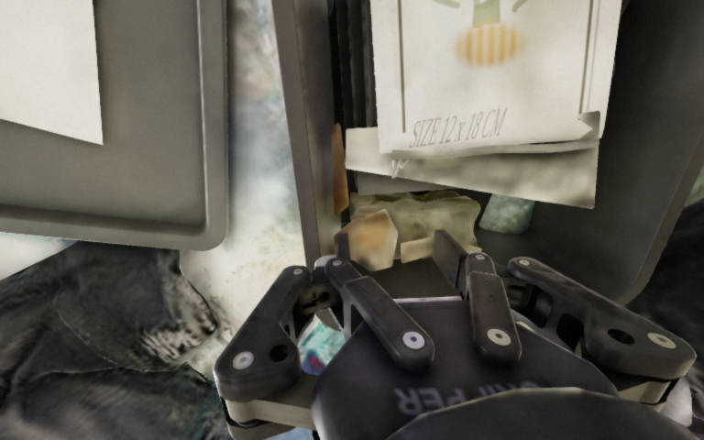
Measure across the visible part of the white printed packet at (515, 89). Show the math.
True span: about 14.4 cm
Opposite edges: (375, 89), (609, 89)
Span in the image = 609 - 375 = 234 px
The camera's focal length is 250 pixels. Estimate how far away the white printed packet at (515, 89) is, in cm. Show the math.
Depth = focal length * true span / span in the image = 250 * 14.4 / 234 = 15.4 cm
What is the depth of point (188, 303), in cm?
25.9
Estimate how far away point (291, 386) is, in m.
0.072
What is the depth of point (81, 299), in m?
0.243
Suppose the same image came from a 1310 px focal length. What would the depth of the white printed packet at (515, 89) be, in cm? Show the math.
Depth = focal length * true span / span in the image = 1310 * 14.4 / 234 = 80.6 cm
